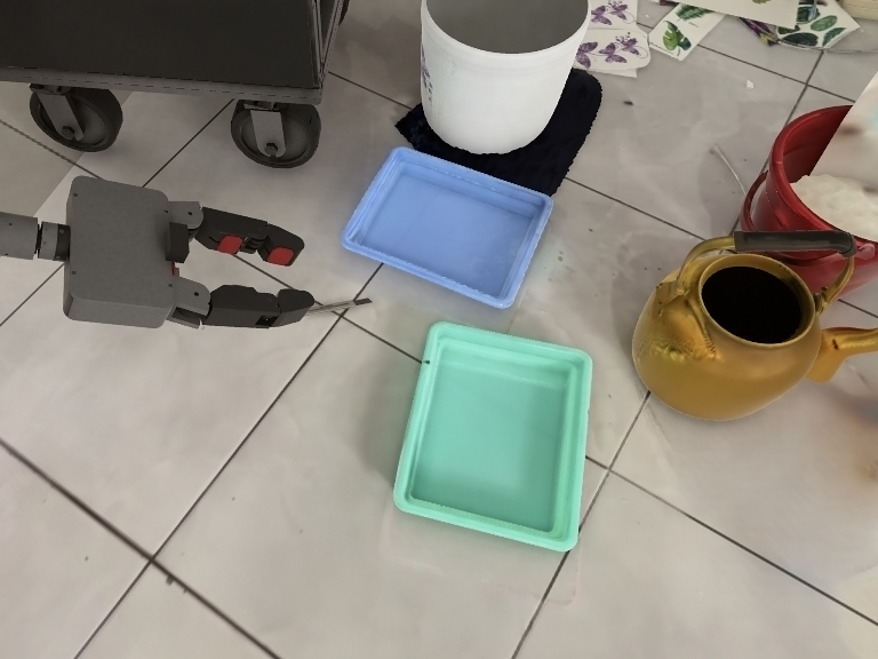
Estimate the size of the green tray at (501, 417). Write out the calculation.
Actual span ≈ 21.9 cm
Opposite edges: (409, 417), (585, 453)
Span in pixels = √((585 - 409)² + (453 - 417)²) = 180 px
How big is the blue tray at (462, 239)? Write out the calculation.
Actual span ≈ 26.8 cm
Opposite edges: (367, 190), (532, 255)
Span in pixels = √((532 - 367)² + (255 - 190)²) = 177 px
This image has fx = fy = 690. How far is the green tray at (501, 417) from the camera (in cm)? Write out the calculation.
Depth = focal length × actual span / span in pixels = 690 × 21.9 / 180 = 83.9 cm
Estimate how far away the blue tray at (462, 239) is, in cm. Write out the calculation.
Depth = focal length × actual span / span in pixels = 690 × 26.8 / 177 = 104.5 cm
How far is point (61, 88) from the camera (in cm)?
102.8
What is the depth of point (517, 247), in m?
1.048
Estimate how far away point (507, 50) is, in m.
1.199
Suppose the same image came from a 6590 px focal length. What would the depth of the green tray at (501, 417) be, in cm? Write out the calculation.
Depth = focal length × actual span / span in pixels = 6590 × 21.9 / 180 = 801.8 cm
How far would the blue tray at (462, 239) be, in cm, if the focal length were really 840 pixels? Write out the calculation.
Depth = focal length × actual span / span in pixels = 840 × 26.8 / 177 = 127.2 cm
